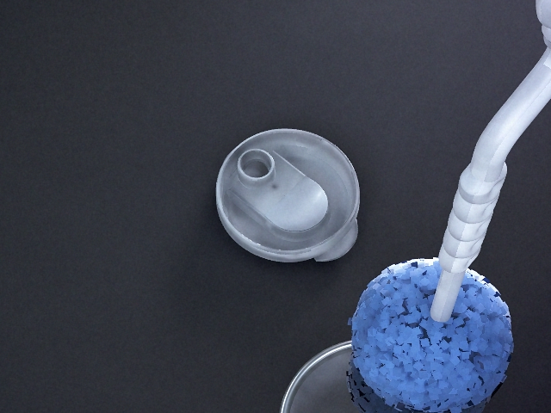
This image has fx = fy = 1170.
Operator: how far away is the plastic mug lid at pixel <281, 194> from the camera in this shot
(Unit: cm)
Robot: I'd estimate 70.6 centimetres.
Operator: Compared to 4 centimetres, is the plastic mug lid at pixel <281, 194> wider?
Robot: Yes
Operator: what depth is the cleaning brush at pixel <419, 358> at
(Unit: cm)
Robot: Maybe 41.9 centimetres.
